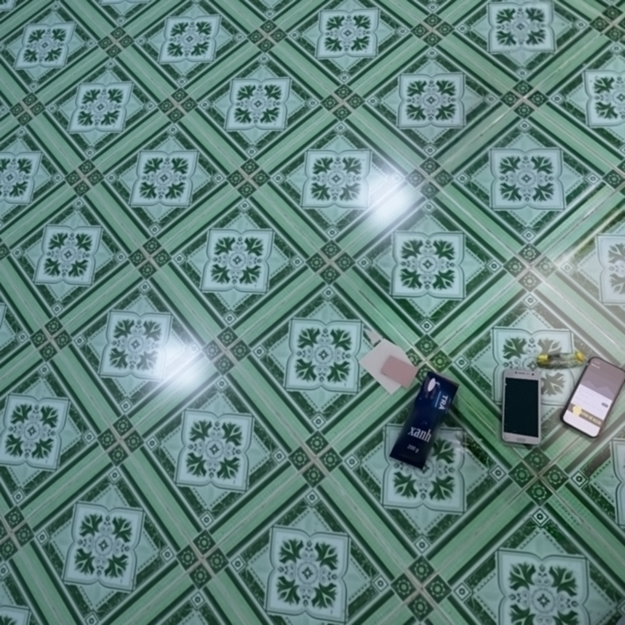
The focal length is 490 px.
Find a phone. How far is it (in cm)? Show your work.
Position in the image: (524, 397)
Endpoints: (520, 369), (520, 442)
Size in the image = 442 − 369 = 73 px
Real size ≈ 14.6 cm
Distance from the camera = focal length × real size / size in the image = 490 × 14.6 / 73 = 98.0 cm
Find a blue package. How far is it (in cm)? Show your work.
Position in the image: (420, 412)
Endpoints: (405, 463), (444, 374)
Size in the image = √((444 − 405)² + (463 − 374)²) = 97 px
Real size ≈ 19.7 cm
Distance from the camera = focal length × real size / size in the image = 490 × 19.7 / 97 = 99.5 cm
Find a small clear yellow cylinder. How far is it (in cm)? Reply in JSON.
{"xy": [545, 361], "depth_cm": 101.2}
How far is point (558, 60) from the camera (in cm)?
120.6
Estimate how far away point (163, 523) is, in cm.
104.2
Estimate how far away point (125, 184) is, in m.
1.278
